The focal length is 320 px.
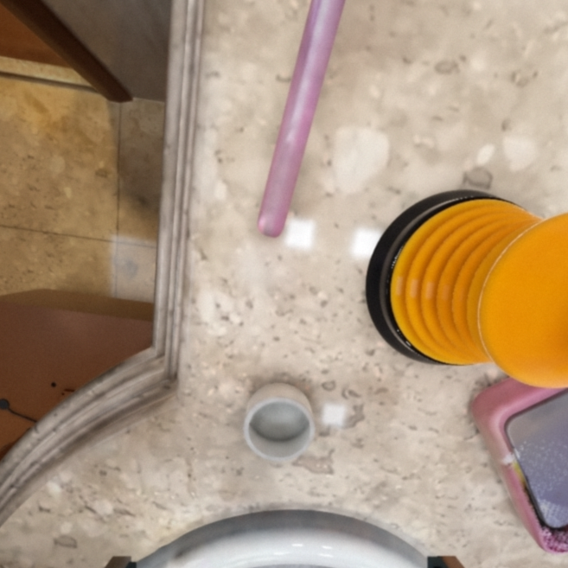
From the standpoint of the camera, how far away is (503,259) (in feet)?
0.360

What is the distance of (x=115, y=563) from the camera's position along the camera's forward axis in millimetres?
84

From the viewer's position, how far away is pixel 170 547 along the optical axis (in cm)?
19.4

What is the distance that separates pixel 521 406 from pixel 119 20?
2.564 ft

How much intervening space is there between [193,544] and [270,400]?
4.71 inches

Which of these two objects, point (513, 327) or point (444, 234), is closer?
point (513, 327)

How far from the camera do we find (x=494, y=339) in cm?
11.0

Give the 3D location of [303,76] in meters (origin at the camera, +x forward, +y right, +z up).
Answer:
(0.150, 0.008, 0.084)

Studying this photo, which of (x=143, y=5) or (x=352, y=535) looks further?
(x=143, y=5)

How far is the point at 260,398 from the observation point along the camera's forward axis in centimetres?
17.4

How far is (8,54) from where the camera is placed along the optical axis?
0.893 m

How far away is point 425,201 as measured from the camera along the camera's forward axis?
0.592 ft

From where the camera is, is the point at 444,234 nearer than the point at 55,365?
Yes

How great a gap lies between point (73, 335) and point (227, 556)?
2.297 ft

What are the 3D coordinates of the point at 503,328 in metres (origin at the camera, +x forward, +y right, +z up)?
(0.107, 0.072, -0.017)

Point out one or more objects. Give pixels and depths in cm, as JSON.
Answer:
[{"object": "yellow-orange plunger", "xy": [500, 310], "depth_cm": 10.7}]

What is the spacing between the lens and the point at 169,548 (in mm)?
194

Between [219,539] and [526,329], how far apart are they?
0.686 feet
